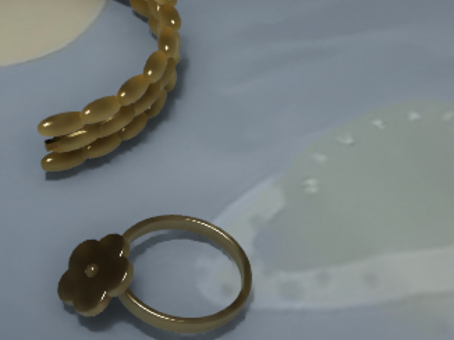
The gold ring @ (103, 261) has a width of 0.025 metres.
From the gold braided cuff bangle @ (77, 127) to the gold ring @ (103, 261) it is 0.023 metres.
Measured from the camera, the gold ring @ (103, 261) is 0.136 metres away.
